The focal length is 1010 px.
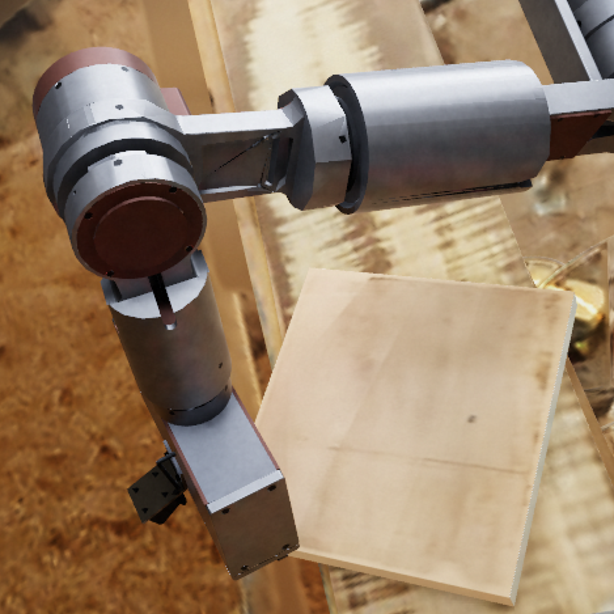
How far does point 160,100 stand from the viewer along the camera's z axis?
0.497 meters

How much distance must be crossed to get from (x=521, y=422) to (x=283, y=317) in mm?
217

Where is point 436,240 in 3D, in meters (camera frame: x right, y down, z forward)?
(0.101, -0.052, 0.788)

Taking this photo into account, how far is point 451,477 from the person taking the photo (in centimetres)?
66.1

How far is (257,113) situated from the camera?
49.9cm

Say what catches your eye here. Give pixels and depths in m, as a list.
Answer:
- small light-brown board [406, 469]: 0.674 m

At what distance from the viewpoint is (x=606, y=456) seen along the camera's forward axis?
674mm

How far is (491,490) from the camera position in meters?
0.648

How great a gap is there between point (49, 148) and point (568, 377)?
1.286 feet

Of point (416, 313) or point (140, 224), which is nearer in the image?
point (140, 224)

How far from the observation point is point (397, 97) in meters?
0.502

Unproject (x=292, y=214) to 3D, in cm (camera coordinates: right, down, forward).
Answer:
(-1.2, -7.8, 85.0)

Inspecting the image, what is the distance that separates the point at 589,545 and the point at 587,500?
29mm

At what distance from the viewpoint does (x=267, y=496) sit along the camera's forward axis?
1.764ft

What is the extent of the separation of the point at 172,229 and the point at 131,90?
0.073m

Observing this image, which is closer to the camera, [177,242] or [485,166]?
[177,242]

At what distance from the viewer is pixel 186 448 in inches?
21.63

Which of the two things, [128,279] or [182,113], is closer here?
[128,279]
